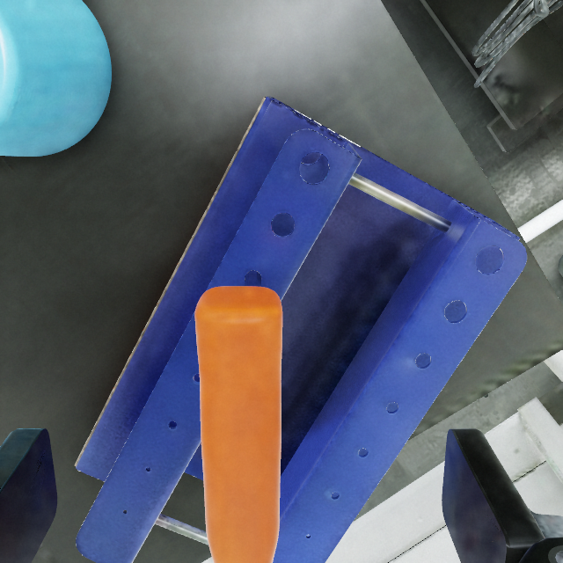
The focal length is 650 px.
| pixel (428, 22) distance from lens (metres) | 1.184 |
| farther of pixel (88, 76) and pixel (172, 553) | pixel (172, 553) |
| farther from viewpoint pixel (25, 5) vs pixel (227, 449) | pixel (25, 5) |
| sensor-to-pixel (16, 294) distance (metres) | 0.312 |
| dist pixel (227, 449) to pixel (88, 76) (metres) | 0.179 |
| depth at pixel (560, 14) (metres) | 1.181 |
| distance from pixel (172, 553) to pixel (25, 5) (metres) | 0.282 |
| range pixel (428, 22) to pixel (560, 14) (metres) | 0.240 |
